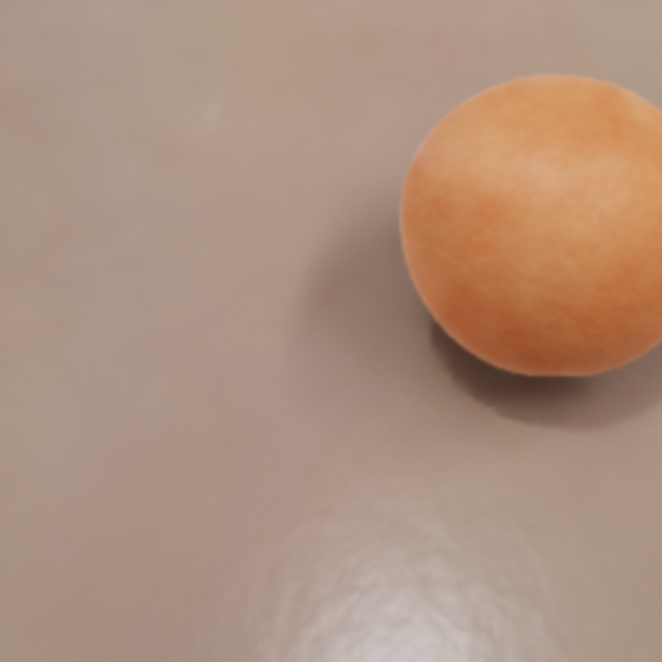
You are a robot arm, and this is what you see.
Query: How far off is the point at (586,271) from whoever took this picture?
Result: 6.0 inches
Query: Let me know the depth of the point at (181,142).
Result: 10.9 inches
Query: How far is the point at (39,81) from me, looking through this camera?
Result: 12.0 inches
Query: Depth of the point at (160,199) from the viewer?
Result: 10.5 inches
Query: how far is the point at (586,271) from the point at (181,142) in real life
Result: 6.8 inches
